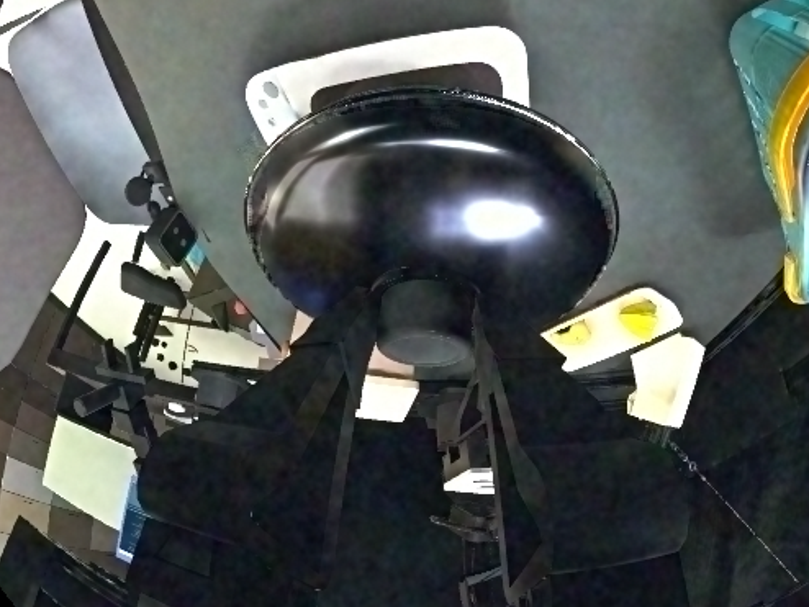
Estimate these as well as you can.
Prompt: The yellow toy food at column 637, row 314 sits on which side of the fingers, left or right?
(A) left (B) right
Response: (B)

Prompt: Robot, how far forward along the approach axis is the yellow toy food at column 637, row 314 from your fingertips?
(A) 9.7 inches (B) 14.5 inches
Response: (A)

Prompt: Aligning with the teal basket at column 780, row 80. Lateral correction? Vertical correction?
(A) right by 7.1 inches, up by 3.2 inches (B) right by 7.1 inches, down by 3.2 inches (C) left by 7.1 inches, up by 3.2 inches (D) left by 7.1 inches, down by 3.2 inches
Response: (A)

